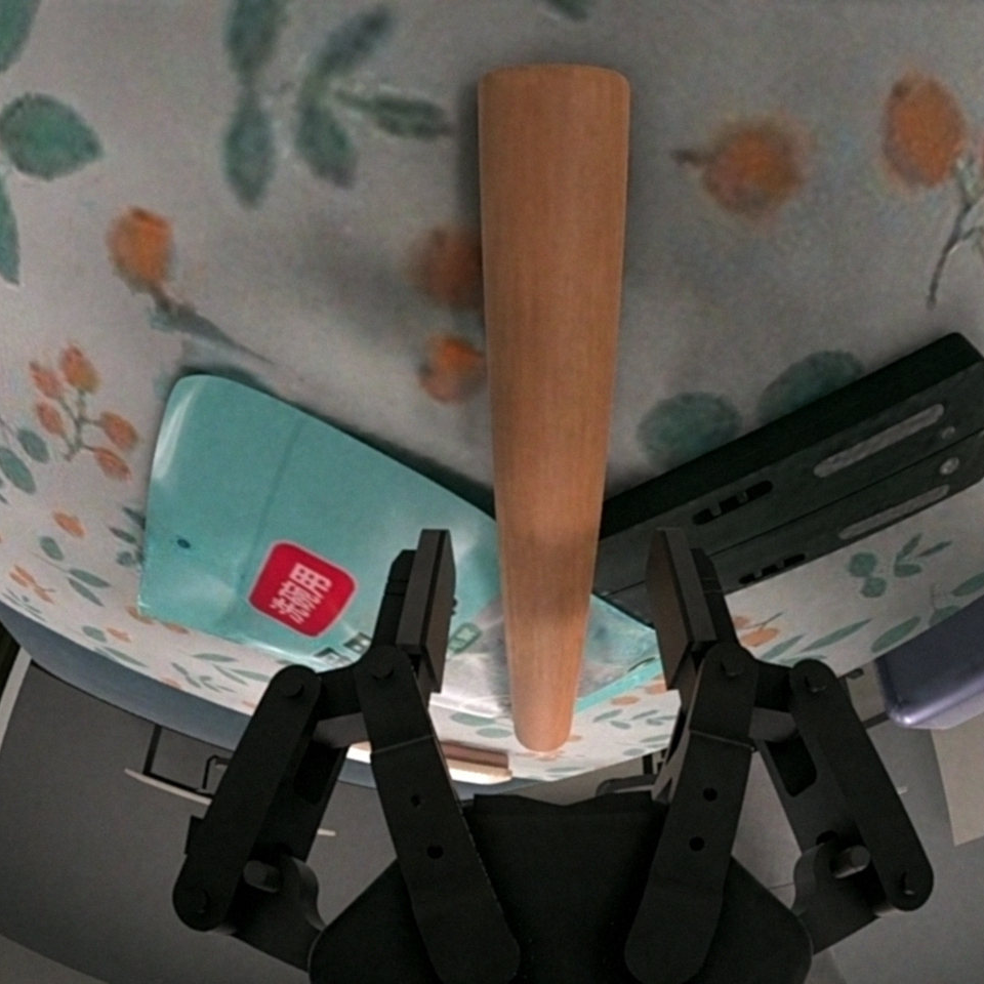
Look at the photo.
How far ahead, along the approach direction, is the spot at pixel [390, 54] from the gripper fingers?
Answer:
18 mm.
With 41 mm more along my pointing direction, would I still be short of the spot at pixel [323, 257]?
a: Yes b: No
Answer:
b: No
How far must I translate sideways so my jaws align with the spot at pixel [390, 54]?
a: right: 33 mm b: left: 33 mm
Answer:
b: left: 33 mm
Am I to the right of the spot at pixel [441, 355], meaning I should slide left?
a: Yes b: No
Answer:
a: Yes
Along the gripper's forward direction, how far do the fingertips have left to the spot at pixel [441, 355]?
a: 29 mm b: 16 mm c: 9 mm
Answer:
a: 29 mm
Is the spot at pixel [323, 257] to the gripper's left or to its right?
a: left b: right
Answer:
a: left
